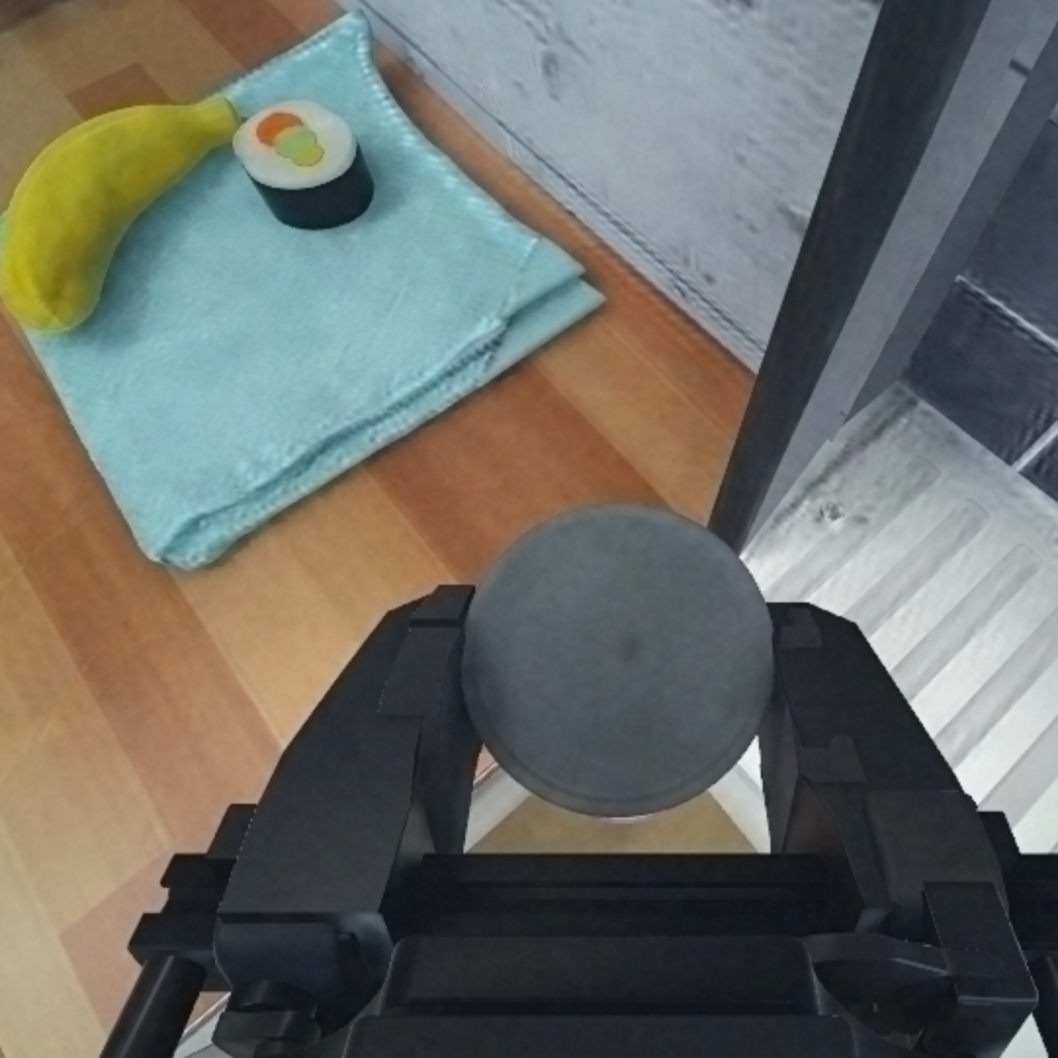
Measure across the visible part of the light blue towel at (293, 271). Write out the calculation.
True span ≈ 14.2 cm
Edge pixels: (68, 418), (457, 166)
Apparent span = √((457 - 68)² + (418 - 166)²) = 463 px
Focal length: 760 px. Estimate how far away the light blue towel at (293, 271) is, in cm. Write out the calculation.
Depth = focal length · true span / apparent span = 760 · 14.2 / 463 = 23.3 cm
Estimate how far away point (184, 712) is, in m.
0.195
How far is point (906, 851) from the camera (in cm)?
7.3
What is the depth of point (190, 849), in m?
0.182
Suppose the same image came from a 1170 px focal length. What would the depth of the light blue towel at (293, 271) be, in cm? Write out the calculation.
Depth = focal length · true span / apparent span = 1170 · 14.2 / 463 = 35.9 cm
